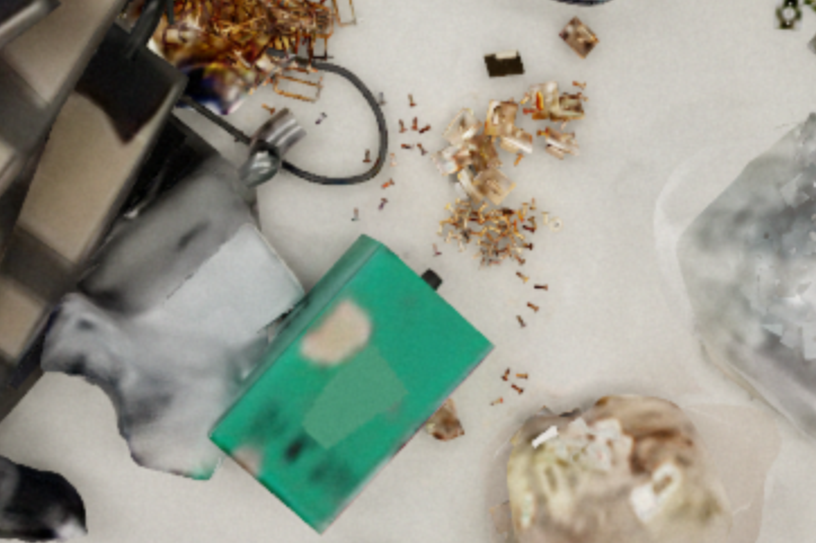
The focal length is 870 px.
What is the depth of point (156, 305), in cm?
56.6
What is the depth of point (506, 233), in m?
0.61
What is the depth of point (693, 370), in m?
0.64
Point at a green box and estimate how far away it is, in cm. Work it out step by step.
Position in the image: (400, 341)
Edge pixels: (256, 479), (440, 277)
Apparent span = sqrt((440 - 256)^2 + (479 - 277)^2) = 273 px
Physical span: about 17.6 cm
Depth = focal length * physical span / apparent span = 870 * 17.6 / 273 = 56.1 cm
